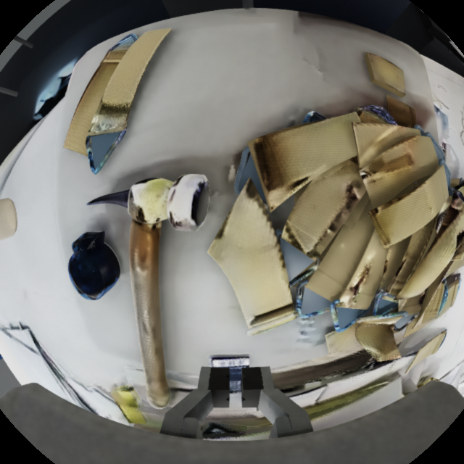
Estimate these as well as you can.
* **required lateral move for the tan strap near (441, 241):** Right.
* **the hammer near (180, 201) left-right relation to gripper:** Left.
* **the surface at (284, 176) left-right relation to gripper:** Right.
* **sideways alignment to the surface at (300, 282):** Right: 0.05 metres.
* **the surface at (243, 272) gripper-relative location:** Right: 0.01 metres, up: 0.04 metres, forward: 0.06 metres.
